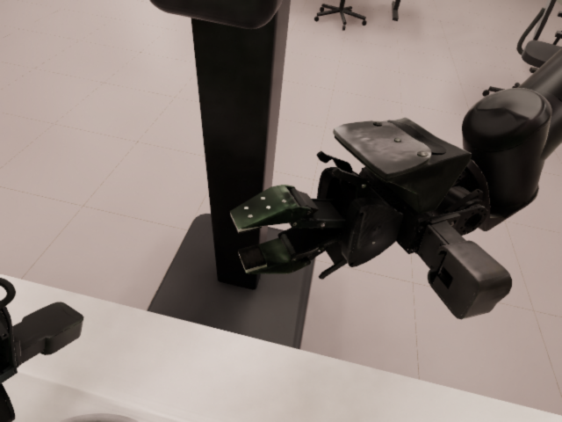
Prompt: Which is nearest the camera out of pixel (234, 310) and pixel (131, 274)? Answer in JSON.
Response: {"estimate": "pixel (234, 310)"}

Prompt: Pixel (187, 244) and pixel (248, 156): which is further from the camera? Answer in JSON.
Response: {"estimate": "pixel (187, 244)"}

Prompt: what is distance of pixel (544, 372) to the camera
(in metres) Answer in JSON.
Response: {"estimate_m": 1.44}

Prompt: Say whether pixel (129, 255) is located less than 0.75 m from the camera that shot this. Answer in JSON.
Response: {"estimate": false}

